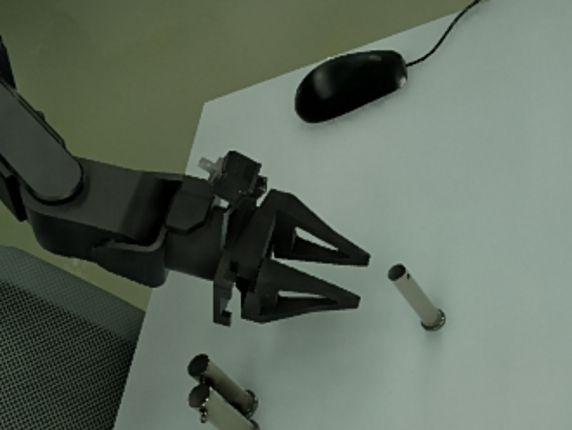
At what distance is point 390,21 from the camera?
2.29 metres

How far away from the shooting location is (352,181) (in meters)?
0.84

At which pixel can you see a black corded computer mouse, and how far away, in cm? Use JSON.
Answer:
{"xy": [359, 87], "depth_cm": 88.4}

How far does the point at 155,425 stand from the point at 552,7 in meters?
0.51

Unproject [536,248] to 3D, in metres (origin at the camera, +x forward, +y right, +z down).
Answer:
(0.692, 0.182, 0.024)

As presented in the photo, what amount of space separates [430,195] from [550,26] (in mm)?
195

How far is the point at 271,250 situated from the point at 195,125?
5.856 feet

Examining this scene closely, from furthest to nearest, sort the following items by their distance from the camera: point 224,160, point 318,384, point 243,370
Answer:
1. point 243,370
2. point 318,384
3. point 224,160

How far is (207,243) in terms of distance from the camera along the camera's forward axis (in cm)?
67.2

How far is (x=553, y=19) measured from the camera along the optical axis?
83.6cm

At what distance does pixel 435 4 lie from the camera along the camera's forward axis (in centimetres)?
224.1

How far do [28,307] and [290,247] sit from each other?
0.872ft

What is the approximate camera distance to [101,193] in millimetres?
685

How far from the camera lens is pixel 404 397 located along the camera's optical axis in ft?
2.20

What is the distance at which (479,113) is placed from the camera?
0.81 metres

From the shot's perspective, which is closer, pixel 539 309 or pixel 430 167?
pixel 539 309

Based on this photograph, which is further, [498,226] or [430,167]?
[430,167]

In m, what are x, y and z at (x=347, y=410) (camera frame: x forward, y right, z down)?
(0.689, 0.045, 0.143)
